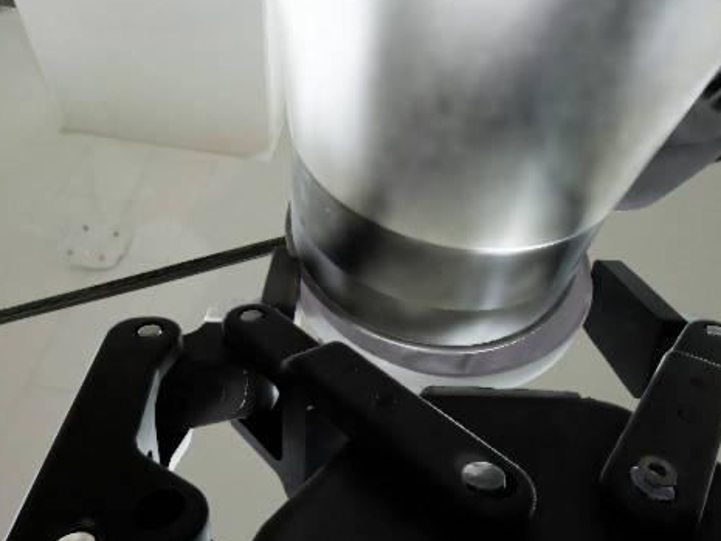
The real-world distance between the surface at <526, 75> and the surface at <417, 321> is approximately 6.6 centimetres.
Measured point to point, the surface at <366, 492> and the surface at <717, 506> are 4.9 centimetres apart.
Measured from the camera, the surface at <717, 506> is 7.9 centimetres away.
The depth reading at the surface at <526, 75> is 7.5 centimetres.
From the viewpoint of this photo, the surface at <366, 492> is 7.8 centimetres away.
